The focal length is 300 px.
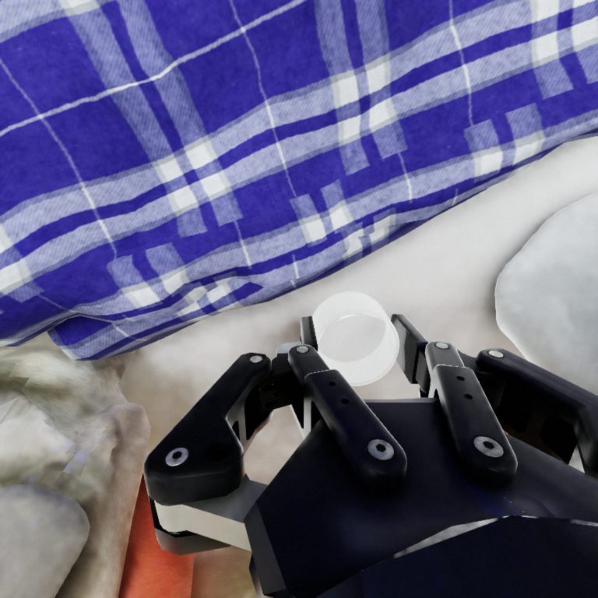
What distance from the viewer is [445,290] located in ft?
0.571

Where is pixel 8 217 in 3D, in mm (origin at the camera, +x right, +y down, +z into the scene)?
(-84, -23, 85)

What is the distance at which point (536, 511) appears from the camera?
0.199ft

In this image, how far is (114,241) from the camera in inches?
3.92

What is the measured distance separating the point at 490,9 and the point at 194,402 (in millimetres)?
232

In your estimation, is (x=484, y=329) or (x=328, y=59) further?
(x=484, y=329)

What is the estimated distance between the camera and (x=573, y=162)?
14.7 centimetres

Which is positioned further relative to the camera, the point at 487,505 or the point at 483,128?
the point at 483,128

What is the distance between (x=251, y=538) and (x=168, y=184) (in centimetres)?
11.0

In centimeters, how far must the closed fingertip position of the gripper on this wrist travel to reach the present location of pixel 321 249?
6.5

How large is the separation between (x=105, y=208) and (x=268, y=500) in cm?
9.8

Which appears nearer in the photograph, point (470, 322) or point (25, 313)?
point (25, 313)

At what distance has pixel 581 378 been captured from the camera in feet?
0.402

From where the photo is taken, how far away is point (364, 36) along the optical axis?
10.2cm

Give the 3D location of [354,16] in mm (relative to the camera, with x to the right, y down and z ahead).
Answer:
(19, -94, 98)

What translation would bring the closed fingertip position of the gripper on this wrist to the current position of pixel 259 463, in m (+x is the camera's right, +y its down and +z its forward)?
(-0.060, 0.112, 0.061)

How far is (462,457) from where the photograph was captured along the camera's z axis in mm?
69

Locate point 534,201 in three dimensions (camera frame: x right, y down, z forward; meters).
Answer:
(0.123, -0.051, 0.154)

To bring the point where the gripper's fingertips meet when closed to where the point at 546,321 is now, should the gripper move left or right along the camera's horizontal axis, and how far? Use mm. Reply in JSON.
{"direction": "right", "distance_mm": 88}

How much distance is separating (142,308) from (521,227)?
0.190 metres

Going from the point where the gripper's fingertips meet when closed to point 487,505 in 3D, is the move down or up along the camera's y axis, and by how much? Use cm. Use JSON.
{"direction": "down", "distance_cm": 2.6}

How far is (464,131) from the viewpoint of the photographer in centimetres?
10.9

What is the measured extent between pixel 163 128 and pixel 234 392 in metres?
0.095

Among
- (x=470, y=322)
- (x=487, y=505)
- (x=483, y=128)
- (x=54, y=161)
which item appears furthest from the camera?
(x=470, y=322)

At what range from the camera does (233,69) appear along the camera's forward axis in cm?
10.1

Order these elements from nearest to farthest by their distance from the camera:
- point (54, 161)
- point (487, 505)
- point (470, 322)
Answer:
point (487, 505) < point (54, 161) < point (470, 322)

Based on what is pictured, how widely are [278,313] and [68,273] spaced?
98mm
